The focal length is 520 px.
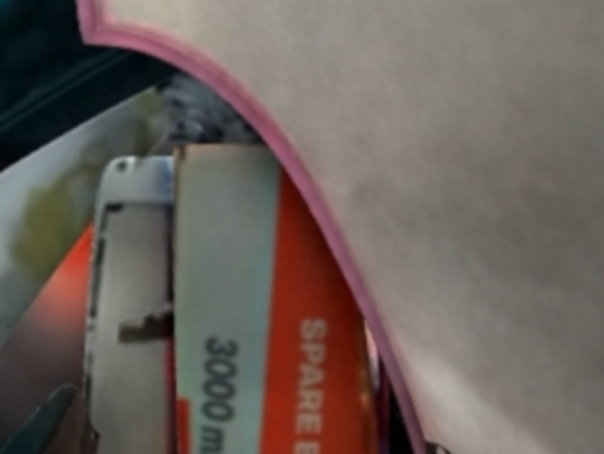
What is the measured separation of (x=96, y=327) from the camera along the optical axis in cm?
11.4

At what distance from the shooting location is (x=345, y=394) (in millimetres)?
112

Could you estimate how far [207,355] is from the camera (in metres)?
0.111

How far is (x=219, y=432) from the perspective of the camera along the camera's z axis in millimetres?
108

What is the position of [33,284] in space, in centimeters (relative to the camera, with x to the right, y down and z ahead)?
(-7.0, 1.5, 12.3)

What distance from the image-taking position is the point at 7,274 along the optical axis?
12.3cm

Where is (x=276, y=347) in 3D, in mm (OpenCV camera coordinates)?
(-5, 27, 113)

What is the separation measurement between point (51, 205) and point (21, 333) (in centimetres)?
3.5

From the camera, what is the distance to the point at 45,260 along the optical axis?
0.408ft

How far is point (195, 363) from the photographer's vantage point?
110 millimetres

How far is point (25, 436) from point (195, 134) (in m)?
0.083

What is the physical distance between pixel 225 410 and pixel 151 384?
0.062 feet

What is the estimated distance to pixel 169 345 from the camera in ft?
0.376

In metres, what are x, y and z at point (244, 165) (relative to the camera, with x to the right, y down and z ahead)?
(-0.013, -0.014, 0.120)

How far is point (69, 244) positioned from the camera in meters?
0.126
